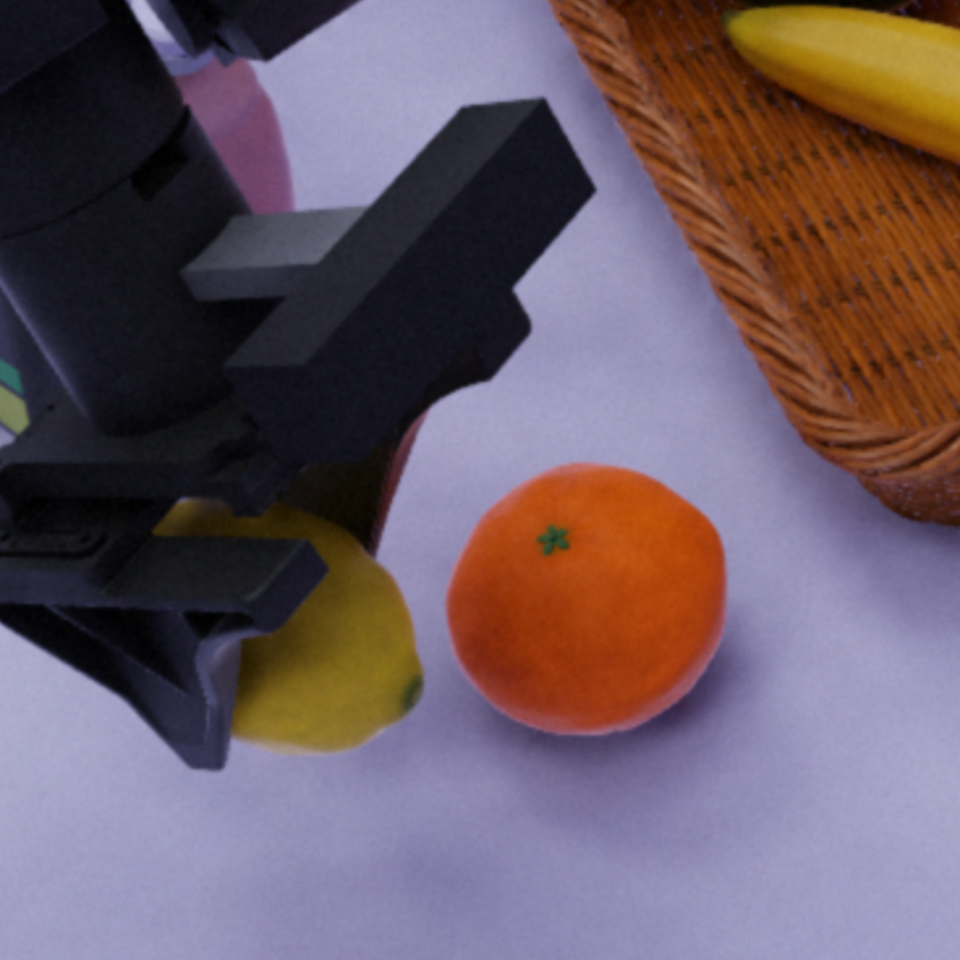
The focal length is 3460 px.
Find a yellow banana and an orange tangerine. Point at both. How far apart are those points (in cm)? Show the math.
Yellow banana: at (867, 66), depth ≈ 103.5 cm
Orange tangerine: at (579, 548), depth ≈ 87.6 cm
Gap in the image plane ≈ 15.1 cm
Depth gap = 103.5 - 87.6 = 15.9 cm
Distance = √(gap in the image plane² + depth gap²) = √(15.1² + 15.9²) = 21.9 cm
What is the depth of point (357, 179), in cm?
106.5
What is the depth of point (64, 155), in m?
0.739
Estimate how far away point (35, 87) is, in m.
0.734
